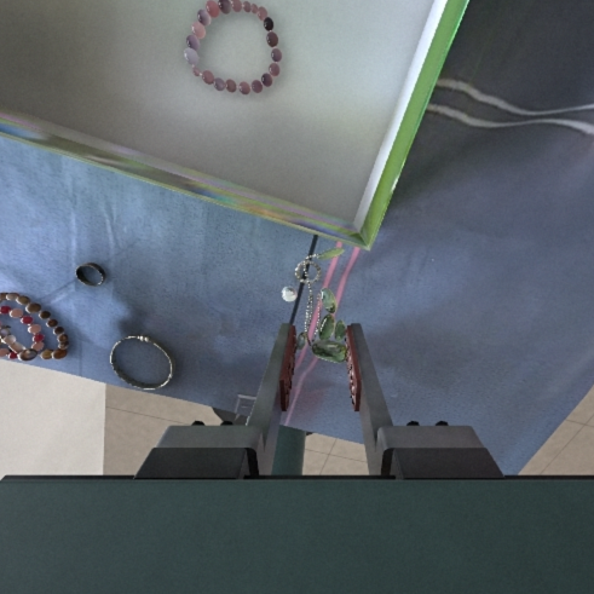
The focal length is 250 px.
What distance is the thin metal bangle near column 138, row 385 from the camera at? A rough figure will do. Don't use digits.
twenty-nine centimetres

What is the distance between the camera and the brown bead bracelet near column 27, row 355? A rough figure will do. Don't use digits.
twenty-seven centimetres

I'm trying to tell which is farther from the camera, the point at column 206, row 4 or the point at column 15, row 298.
the point at column 15, row 298

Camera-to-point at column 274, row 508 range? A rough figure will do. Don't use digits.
five centimetres

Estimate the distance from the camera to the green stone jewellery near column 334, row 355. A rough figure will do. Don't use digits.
thirteen centimetres

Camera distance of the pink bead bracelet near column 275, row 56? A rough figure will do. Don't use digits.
fifteen centimetres

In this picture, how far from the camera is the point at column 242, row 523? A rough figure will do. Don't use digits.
five centimetres

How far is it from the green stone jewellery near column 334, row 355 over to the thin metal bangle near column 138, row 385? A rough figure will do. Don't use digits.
twenty-five centimetres

